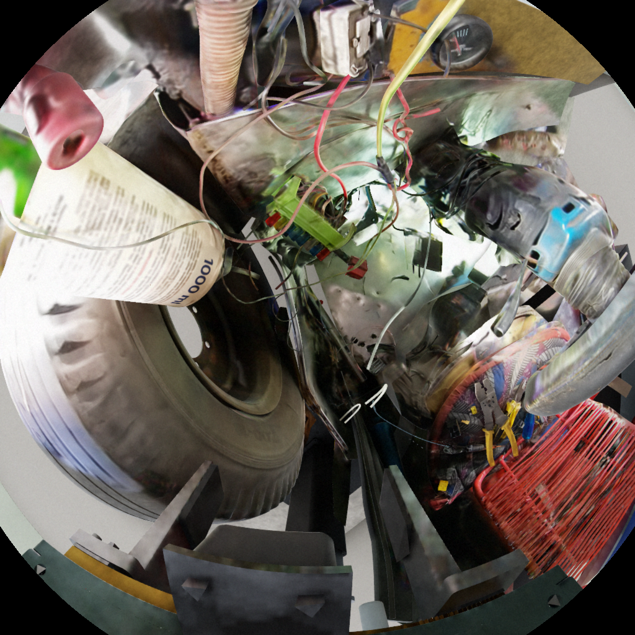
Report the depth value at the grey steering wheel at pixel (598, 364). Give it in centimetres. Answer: About 10.1 cm
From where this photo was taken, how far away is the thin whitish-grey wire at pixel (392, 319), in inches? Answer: About 12.5 in
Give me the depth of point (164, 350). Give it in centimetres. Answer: About 22.5 cm
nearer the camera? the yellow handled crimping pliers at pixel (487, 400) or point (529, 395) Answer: Point (529, 395)
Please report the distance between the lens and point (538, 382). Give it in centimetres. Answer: About 17.5 cm
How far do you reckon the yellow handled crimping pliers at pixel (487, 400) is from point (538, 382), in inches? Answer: About 12.7 in
